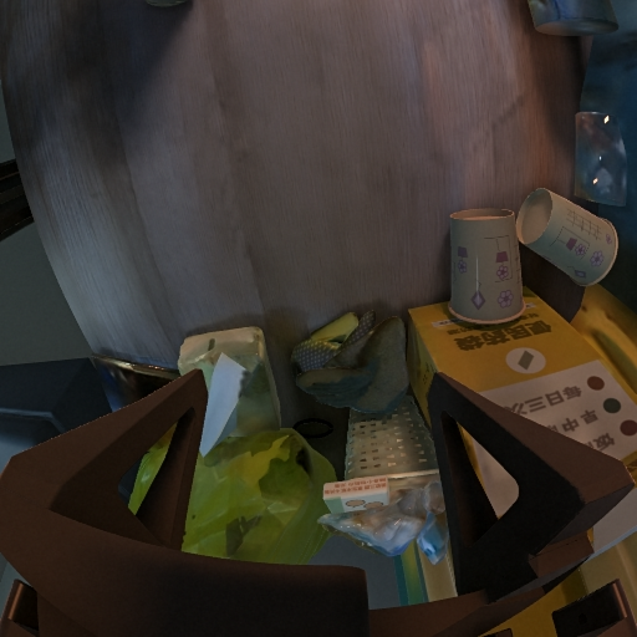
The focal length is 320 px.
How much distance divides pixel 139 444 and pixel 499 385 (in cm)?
20.5

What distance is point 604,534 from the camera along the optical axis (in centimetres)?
7.5

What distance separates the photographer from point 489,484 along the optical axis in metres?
0.149

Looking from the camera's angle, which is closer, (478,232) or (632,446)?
(632,446)

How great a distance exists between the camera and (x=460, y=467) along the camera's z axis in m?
0.092

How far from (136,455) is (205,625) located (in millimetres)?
49

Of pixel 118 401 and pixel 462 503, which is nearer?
pixel 462 503

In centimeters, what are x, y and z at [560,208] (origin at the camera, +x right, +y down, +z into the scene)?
(19.7, -9.0, 20.1)

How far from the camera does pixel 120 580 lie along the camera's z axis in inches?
1.13

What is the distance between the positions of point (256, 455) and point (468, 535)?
10.73 inches

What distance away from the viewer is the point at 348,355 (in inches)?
11.58

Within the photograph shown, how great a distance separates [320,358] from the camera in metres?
0.312

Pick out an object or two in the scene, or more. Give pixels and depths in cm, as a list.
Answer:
- small white rectangular package [368, 488]: 26.4 cm
- grey glove [361, 388]: 30.4 cm
- clear glass [602, 151]: 17.3 cm
- patterned paper cup [477, 245]: 22.0 cm

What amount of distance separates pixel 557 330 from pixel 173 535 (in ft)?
0.934

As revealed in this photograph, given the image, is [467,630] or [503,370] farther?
[503,370]

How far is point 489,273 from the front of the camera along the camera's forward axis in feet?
0.731

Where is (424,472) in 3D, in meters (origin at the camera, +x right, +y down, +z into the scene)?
(0.099, 0.143, 0.268)

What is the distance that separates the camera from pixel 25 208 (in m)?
0.288
